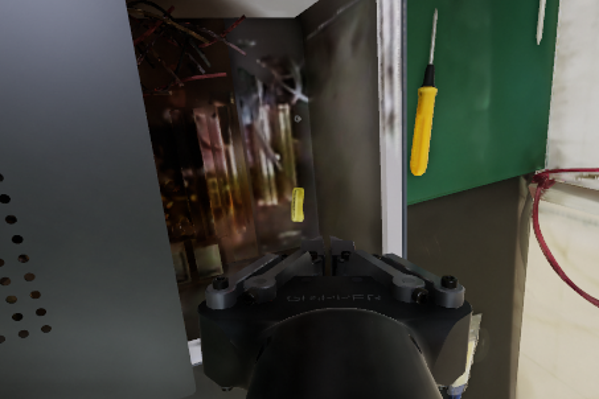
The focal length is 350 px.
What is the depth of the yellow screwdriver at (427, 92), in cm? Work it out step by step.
Actual size ≈ 17.1 cm
Endpoints: (418, 175), (436, 10)
Size in the image = √((436 − 418)² + (175 − 10)²) = 166 px
Distance from the camera = focal length × actual size / size in the image = 350 × 17.1 / 166 = 36.1 cm
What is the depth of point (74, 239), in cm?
16.0
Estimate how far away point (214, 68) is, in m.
0.289
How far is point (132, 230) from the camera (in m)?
0.168
